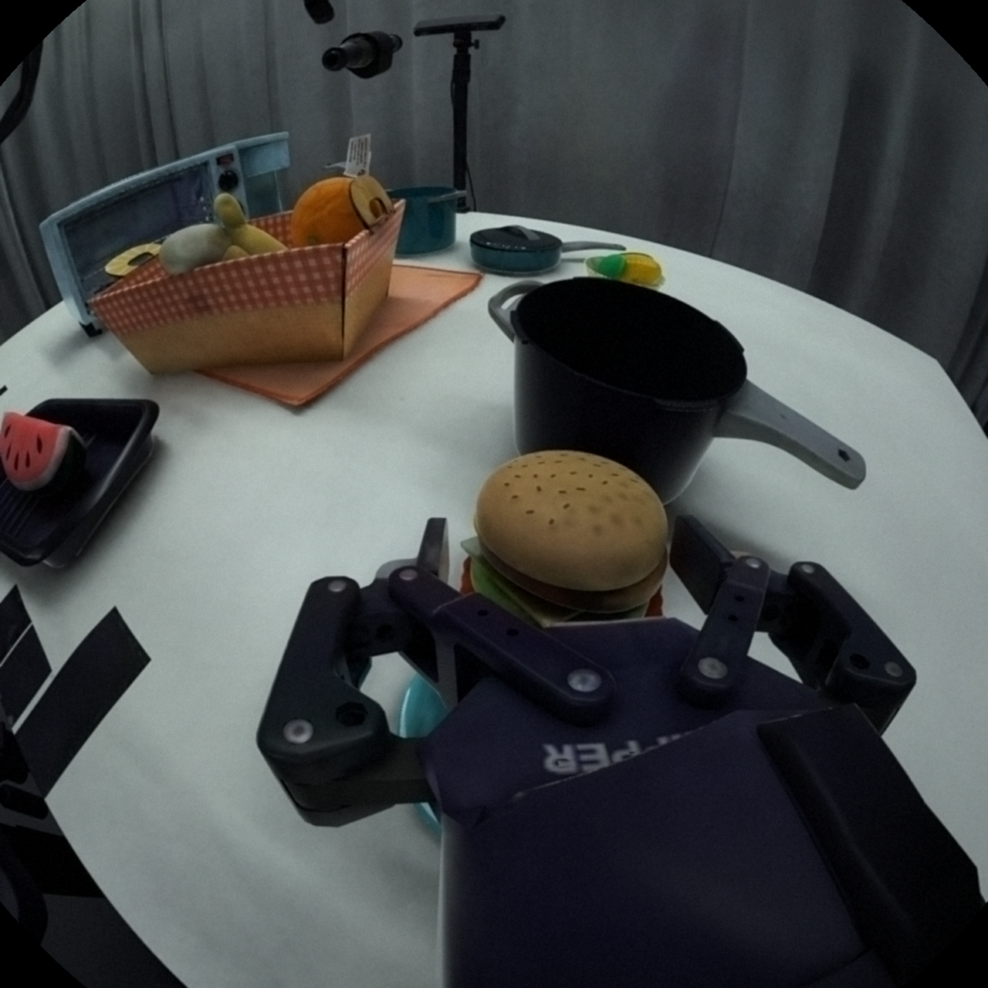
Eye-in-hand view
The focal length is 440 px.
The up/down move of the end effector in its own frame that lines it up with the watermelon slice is 20 mm up.
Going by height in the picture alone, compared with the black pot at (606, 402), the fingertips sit lower.
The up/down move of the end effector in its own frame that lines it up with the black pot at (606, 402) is 48 mm up.
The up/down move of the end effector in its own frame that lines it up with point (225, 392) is 41 mm up.
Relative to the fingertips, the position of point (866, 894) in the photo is lower.
